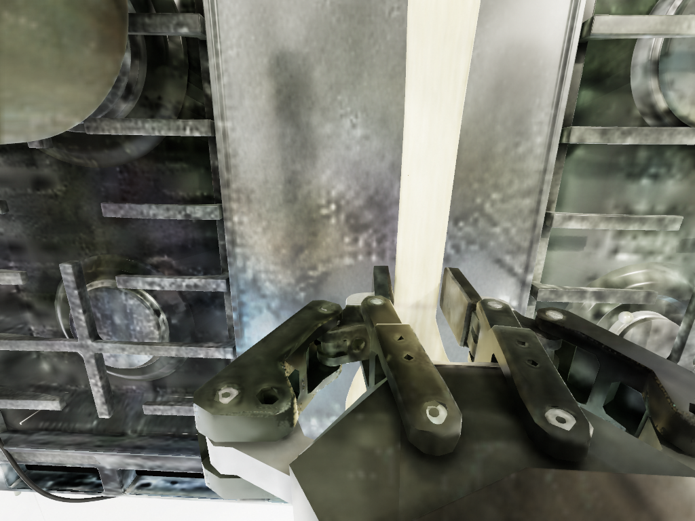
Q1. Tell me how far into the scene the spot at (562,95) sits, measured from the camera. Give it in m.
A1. Estimated at 0.215 m.

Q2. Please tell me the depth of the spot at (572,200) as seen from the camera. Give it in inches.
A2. Estimated at 11.1 in.

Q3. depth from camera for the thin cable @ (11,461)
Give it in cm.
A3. Roughly 32.1 cm from the viewpoint.

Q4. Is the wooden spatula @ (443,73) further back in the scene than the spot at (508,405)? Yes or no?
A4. Yes

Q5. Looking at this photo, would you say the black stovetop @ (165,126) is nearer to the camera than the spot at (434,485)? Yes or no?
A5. No

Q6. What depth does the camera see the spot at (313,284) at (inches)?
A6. 10.4 in or so.

